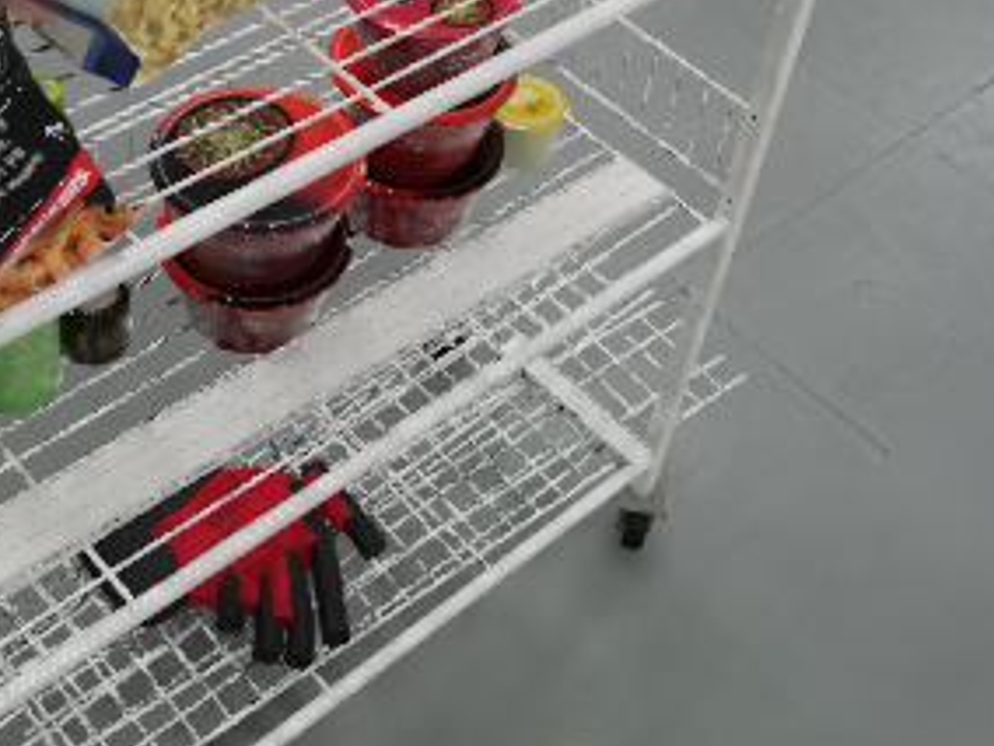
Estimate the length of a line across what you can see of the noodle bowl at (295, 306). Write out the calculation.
True span ≈ 10.2 cm
Edge pixels: (185, 311), (346, 272)
Span in the image = sqrt((346 - 185)^2 + (311 - 272)^2) = 166 px
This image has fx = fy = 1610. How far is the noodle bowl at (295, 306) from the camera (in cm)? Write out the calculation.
Depth = focal length * true span / span in the image = 1610 * 10.2 / 166 = 98.9 cm
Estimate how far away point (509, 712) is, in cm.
124.8
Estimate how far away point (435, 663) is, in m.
1.273
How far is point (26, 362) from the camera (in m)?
0.919
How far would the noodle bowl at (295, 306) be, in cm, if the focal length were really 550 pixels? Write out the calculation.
Depth = focal length * true span / span in the image = 550 * 10.2 / 166 = 33.8 cm
